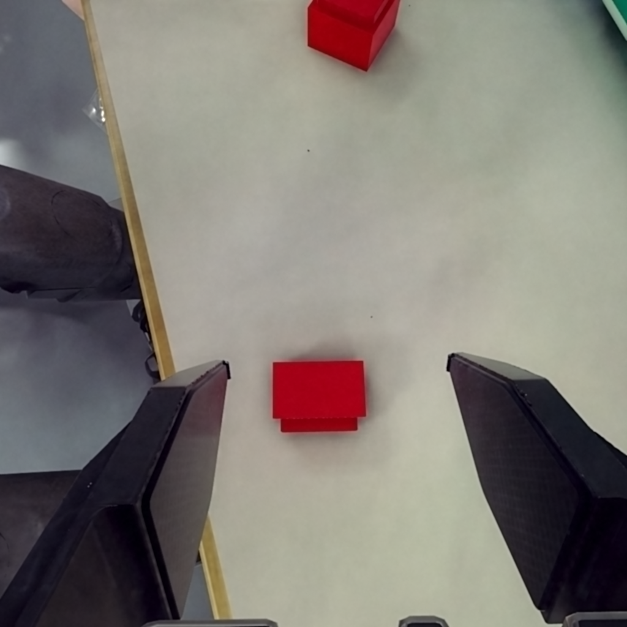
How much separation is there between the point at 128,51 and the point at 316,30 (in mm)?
87

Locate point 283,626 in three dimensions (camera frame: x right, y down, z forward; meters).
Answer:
(-0.010, 0.101, 0.133)

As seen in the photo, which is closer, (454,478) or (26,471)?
(454,478)

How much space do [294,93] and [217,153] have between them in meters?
0.045

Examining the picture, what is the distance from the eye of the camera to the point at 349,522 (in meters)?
0.141

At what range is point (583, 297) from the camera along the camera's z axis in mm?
163

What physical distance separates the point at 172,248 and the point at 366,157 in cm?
9.0

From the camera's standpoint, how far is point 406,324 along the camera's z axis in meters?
0.159

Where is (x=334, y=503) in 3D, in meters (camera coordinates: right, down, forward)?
(0.007, 0.066, 0.142)

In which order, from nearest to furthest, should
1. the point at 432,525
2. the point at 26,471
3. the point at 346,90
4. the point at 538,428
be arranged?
the point at 538,428
the point at 432,525
the point at 346,90
the point at 26,471

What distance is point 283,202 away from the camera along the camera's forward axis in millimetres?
171

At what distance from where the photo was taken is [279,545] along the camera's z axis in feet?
0.456

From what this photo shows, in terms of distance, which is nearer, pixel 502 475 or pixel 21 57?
pixel 502 475

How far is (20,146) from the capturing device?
1055 mm

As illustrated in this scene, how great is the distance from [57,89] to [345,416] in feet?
4.415

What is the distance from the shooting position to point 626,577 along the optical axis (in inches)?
2.08

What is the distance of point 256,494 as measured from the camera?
0.143 metres
